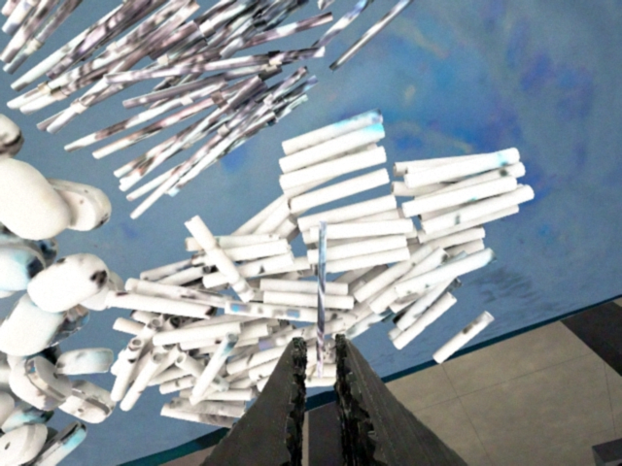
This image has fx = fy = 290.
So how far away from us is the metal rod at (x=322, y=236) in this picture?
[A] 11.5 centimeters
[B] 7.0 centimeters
A

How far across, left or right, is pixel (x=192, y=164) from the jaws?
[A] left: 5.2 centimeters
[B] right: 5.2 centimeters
A

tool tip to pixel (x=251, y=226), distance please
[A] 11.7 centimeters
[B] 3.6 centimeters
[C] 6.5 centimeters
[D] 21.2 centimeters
C

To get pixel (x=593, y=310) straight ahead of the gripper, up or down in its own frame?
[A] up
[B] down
B

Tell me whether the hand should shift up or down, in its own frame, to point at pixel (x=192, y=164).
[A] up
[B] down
A

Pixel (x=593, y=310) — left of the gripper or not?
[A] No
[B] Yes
A

